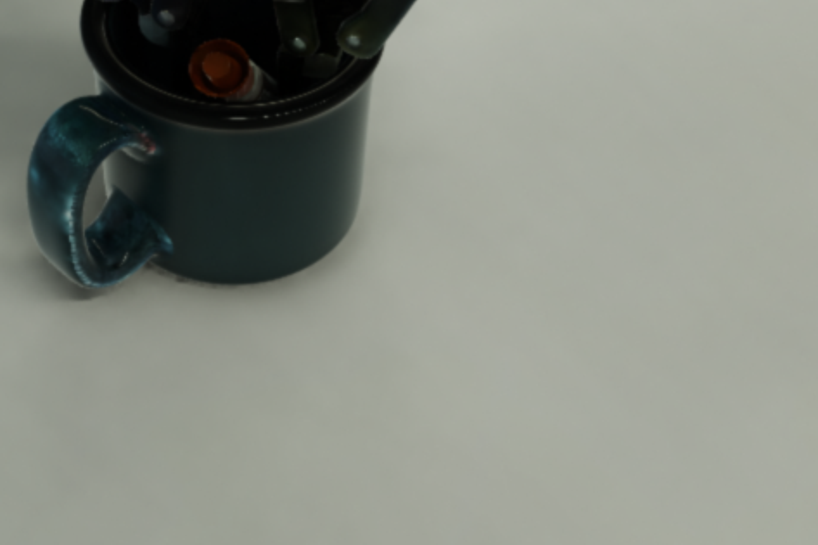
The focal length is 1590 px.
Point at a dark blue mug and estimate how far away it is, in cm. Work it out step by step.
Position in the image: (275, 205)
Edge pixels: (40, 130), (363, 188)
Apparent span = sqrt((363 - 40)**2 + (188 - 130)**2) = 328 px
Real span ~ 11.9 cm
Depth = focal length * real span / apparent span = 1590 * 11.9 / 328 = 57.7 cm
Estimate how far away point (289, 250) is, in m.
0.58
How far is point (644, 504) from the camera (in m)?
0.55
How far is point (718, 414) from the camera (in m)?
0.58
